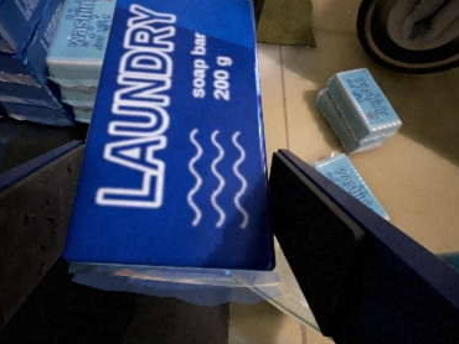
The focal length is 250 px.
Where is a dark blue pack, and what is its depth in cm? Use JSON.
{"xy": [147, 223], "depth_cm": 7.5}
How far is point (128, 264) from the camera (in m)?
0.072
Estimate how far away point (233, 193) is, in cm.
8.0
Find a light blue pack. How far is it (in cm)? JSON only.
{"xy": [367, 118], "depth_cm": 31.8}
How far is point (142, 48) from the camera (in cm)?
10.1
